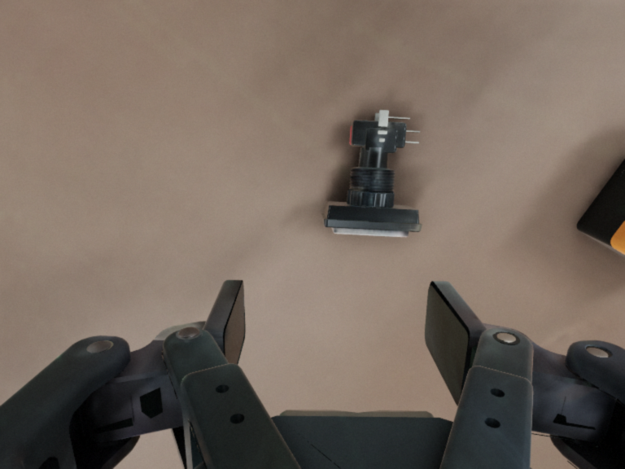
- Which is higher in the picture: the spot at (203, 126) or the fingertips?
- the spot at (203, 126)
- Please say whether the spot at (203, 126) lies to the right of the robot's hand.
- nope
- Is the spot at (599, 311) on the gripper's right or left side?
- right
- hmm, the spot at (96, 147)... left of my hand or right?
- left
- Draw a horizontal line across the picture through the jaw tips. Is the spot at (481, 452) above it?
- nope
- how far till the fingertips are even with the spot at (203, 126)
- 4.3 inches
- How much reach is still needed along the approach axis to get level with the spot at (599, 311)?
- 4.5 inches
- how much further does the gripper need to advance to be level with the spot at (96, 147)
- 4.3 inches
